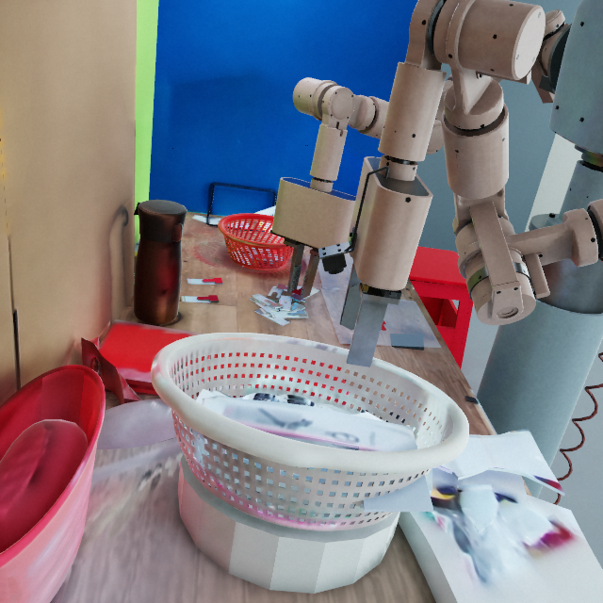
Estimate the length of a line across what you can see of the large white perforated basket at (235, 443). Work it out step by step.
True size ≈ 24.7 cm
Opposite edges: (162, 399), (433, 467)
Size in pixels = √((433 - 162)² + (467 - 399)²) = 279 px
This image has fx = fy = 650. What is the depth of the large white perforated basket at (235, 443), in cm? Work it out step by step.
Depth = focal length · true size / size in pixels = 650 · 24.7 / 279 = 57.5 cm
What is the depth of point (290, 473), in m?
0.558
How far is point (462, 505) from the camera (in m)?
0.723
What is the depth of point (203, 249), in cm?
134.9
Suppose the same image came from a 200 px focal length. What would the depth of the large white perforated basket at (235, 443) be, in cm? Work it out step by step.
Depth = focal length · true size / size in pixels = 200 · 24.7 / 279 = 17.7 cm
